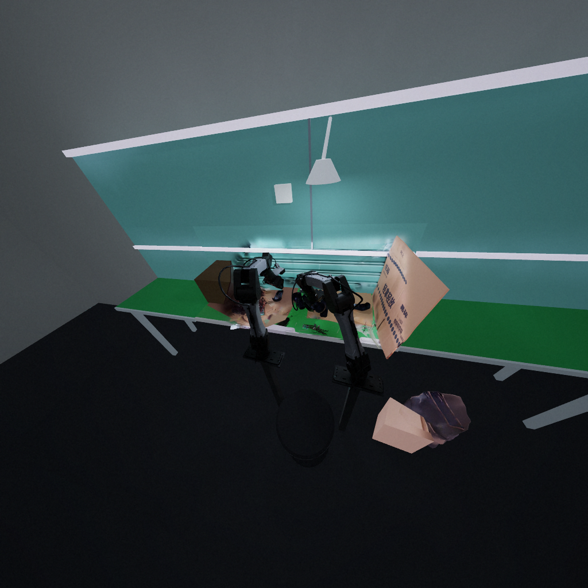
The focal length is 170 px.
Q1. Tell me: the green work mat near 333,329 or the large cardboard box near 406,285, which is nearer the camera? Tell me briefly.
A1. The large cardboard box, by the look of it.

Q2. Estimate the true distance between the green work mat near 333,329 and the large cardboard box near 406,285. Tell me briefly.
A2. Looks like 0.425m.

Q3. What is the distance between the carton near 402,431 and the stool near 299,433, measured point to point? Tell me briefly.
A3. approx 0.571m

Q4. What's the depth of the stool near 299,433 in this frame? Answer in a sentence.
A4. The depth is 0.884m.

Q5. Work out how far pixel 355,351 is from the camera's viewpoint. Tell me briefly.
A5. Around 0.662m.

